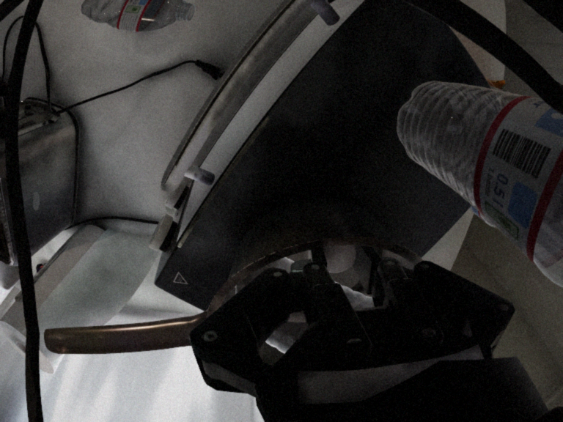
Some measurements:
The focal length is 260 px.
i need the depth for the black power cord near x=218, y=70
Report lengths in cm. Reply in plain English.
Along the camera's viewing axis, the black power cord near x=218, y=70 is 29.7 centimetres out.
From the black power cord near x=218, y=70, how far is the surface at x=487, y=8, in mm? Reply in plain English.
The surface at x=487, y=8 lies at a distance from the black power cord near x=218, y=70 of about 496 millimetres.
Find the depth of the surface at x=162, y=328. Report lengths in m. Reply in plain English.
Seen from the camera, the surface at x=162, y=328 lies at a depth of 0.152 metres.
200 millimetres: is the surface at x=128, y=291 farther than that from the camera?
Yes
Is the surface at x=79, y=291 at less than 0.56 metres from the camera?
Yes
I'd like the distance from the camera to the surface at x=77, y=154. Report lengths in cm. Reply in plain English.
The surface at x=77, y=154 sits 33.8 centimetres from the camera.
